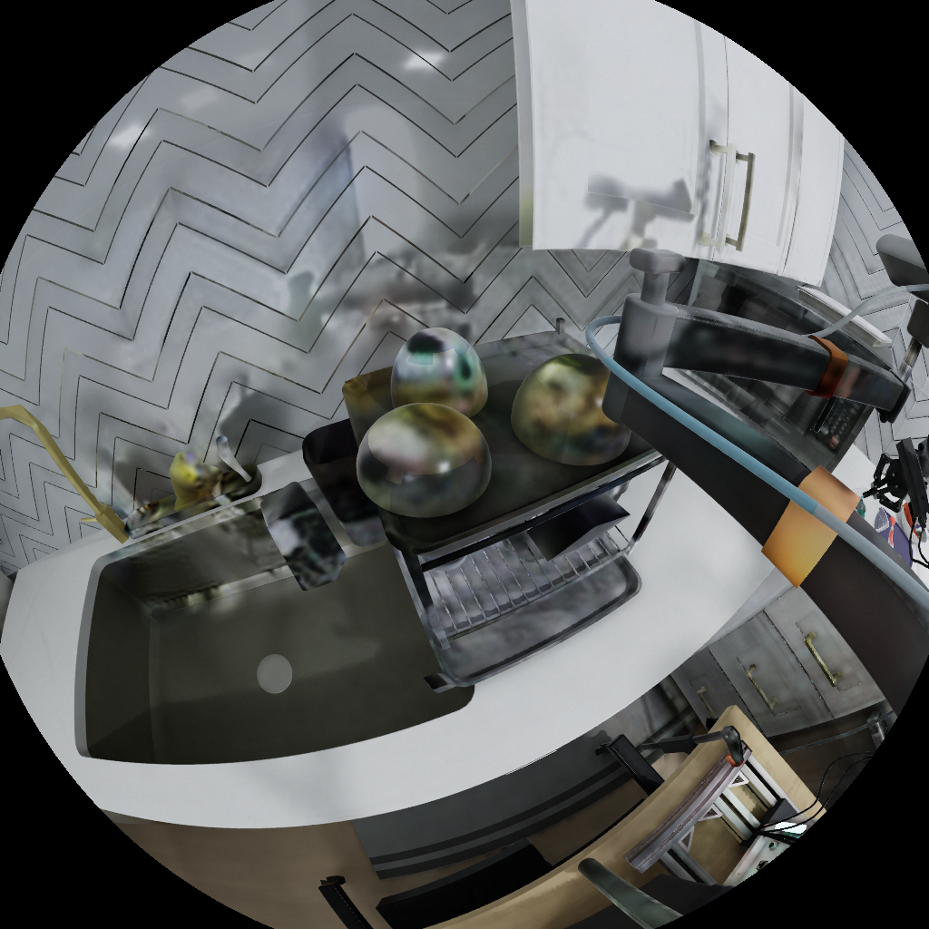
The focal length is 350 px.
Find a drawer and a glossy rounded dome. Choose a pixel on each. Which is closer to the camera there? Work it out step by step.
Drawer: at (757, 683), depth ≈ 52.9 cm
Glossy rounded dome: at (429, 445), depth ≈ 22.1 cm
Depths: 22.1 < 52.9
Answer: glossy rounded dome
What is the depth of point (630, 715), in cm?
92.8
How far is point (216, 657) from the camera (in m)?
0.559
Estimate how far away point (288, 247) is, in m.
0.407
